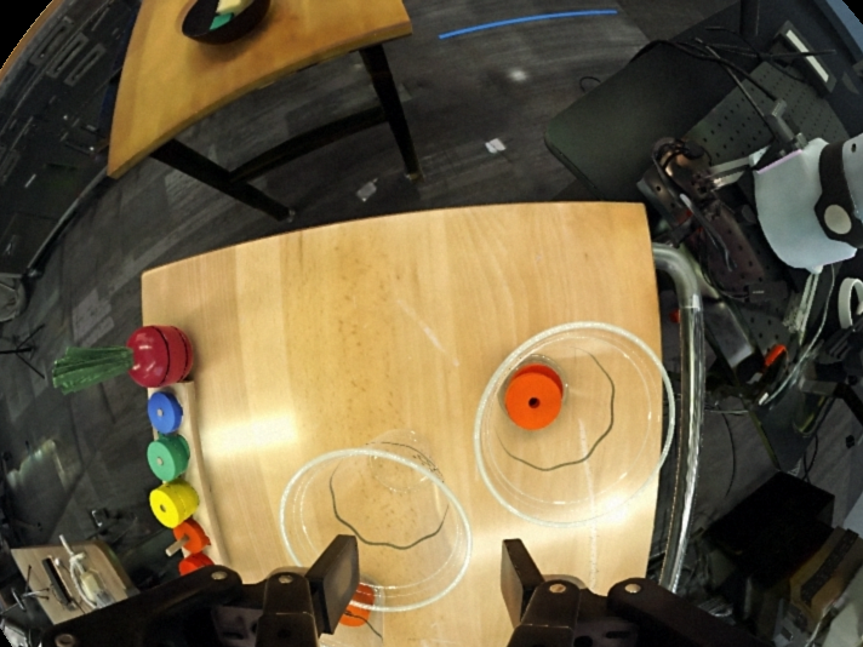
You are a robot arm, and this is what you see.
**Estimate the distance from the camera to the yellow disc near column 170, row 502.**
The estimated depth of the yellow disc near column 170, row 502 from the camera is 8.8 inches.

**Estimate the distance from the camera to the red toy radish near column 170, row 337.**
The estimated depth of the red toy radish near column 170, row 337 from the camera is 8.9 inches.

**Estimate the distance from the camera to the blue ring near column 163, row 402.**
The estimated depth of the blue ring near column 163, row 402 from the camera is 9.4 inches.

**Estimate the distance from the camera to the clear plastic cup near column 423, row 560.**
The estimated depth of the clear plastic cup near column 423, row 560 from the camera is 7.1 inches.

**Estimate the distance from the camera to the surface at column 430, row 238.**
The estimated depth of the surface at column 430, row 238 from the camera is 9.7 inches.

